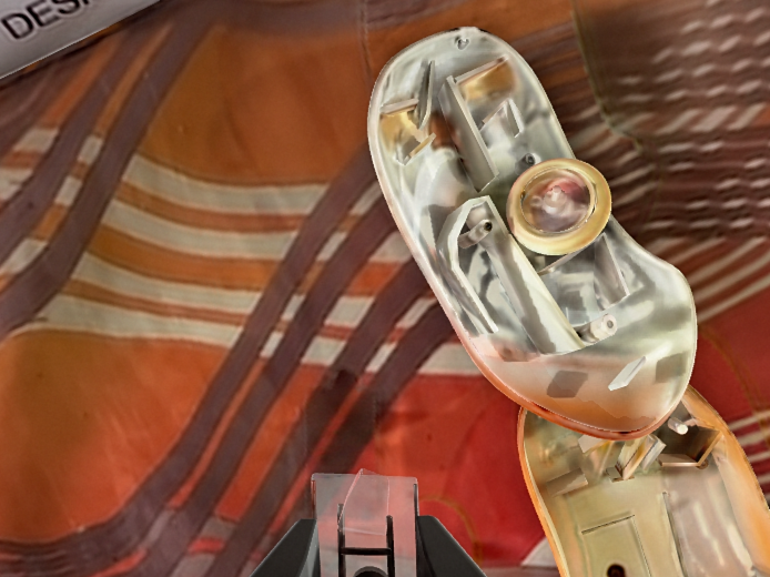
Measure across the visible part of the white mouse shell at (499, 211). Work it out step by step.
Physical span ~ 10.3 cm
Opposite edges: (389, 61), (658, 427)
Span in the image = sqrt((658 - 389)**2 + (427 - 61)**2) = 454 px
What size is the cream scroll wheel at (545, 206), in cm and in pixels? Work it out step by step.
Physical span ~ 2.4 cm
Opposite edges: (505, 206), (611, 206)
Span in the image = 611 - 505 = 106 px
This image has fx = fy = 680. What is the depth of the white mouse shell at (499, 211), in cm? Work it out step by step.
Depth = focal length * physical span / span in the image = 680 * 10.3 / 454 = 15.4 cm
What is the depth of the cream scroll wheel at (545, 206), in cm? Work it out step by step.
Depth = focal length * physical span / span in the image = 680 * 2.4 / 106 = 15.4 cm
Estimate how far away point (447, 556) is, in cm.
8.9
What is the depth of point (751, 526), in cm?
16.9
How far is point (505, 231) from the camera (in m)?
0.161
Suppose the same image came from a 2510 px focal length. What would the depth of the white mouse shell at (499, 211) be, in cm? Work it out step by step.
Depth = focal length * physical span / span in the image = 2510 * 10.3 / 454 = 56.9 cm
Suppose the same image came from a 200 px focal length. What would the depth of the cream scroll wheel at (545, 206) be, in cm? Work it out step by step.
Depth = focal length * physical span / span in the image = 200 * 2.4 / 106 = 4.5 cm
